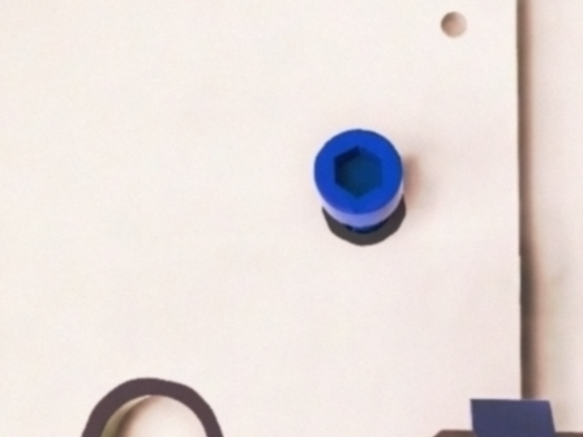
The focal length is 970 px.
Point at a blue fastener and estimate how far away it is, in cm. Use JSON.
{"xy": [342, 172], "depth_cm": 13.9}
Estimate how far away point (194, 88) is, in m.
0.15
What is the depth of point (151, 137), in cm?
15.3
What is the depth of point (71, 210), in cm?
15.2
